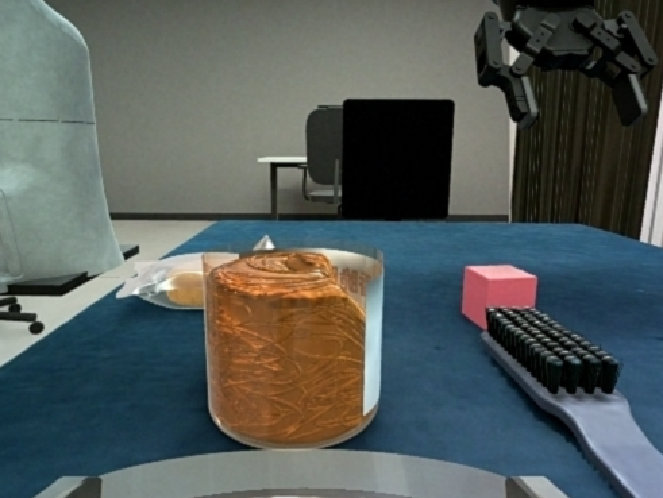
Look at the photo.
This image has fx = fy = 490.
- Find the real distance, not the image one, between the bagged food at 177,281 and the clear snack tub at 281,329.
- roughly 20.2 cm
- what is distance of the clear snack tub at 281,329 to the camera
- roughly 18.1 cm
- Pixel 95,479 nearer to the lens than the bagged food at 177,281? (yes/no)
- yes
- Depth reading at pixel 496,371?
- roughly 27.0 cm
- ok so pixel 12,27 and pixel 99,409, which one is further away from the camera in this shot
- pixel 12,27
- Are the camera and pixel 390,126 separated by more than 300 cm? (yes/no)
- no
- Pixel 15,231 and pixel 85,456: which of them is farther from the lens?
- pixel 15,231
